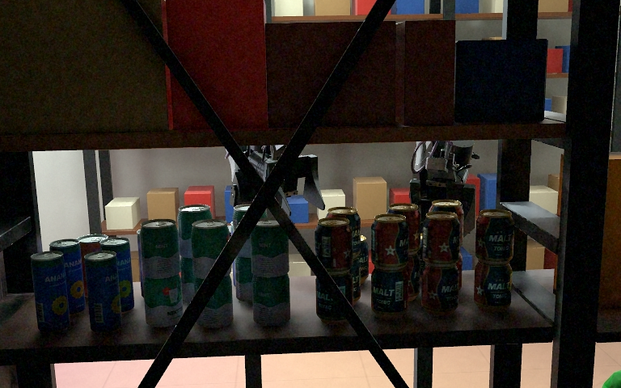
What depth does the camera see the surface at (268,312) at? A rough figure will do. 1.12m.
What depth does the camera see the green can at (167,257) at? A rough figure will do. 1.11m.
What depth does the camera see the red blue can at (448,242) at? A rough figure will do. 1.13m.
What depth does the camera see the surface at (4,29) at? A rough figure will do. 0.98m.
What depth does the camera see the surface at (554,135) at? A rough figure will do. 1.04m.
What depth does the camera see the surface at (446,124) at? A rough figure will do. 1.04m.
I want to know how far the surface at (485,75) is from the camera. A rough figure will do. 1.05m.
